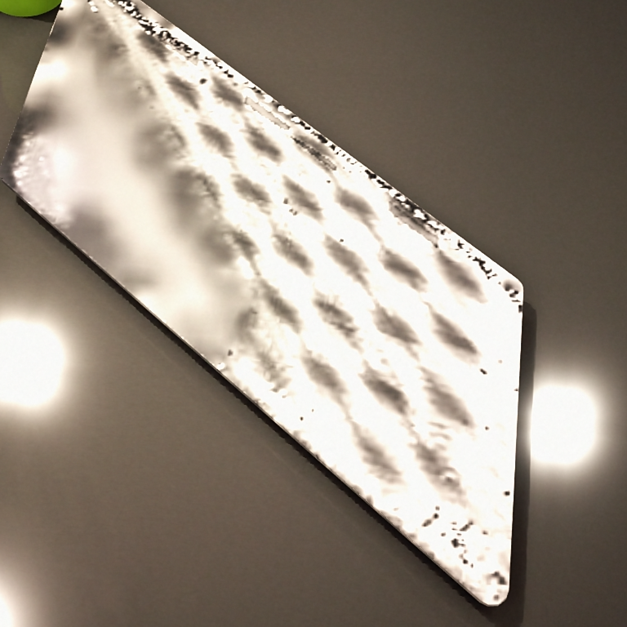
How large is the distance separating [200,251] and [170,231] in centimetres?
2.6

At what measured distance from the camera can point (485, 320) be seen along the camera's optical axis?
704 mm

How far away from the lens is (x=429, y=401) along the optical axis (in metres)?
0.672

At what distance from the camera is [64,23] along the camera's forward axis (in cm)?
83.2

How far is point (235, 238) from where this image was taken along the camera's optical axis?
732 millimetres

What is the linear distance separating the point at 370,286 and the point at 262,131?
0.151m

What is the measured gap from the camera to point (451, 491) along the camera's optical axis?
64.2 cm

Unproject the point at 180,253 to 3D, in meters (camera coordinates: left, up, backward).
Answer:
(0.088, 0.040, -0.724)

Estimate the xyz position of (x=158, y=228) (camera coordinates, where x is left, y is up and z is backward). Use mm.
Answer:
(104, 57, -734)

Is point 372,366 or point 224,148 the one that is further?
point 224,148

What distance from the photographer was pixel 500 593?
61.1cm

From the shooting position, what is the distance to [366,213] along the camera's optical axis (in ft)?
2.448

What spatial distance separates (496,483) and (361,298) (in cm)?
15.0

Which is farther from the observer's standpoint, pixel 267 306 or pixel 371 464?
pixel 267 306

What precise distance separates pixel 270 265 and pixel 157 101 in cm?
16.6

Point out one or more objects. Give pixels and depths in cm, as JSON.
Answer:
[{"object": "flat patterned slab", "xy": [363, 304], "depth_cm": 70.8}]

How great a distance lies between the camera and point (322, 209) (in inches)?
29.40

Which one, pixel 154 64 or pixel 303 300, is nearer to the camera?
pixel 303 300
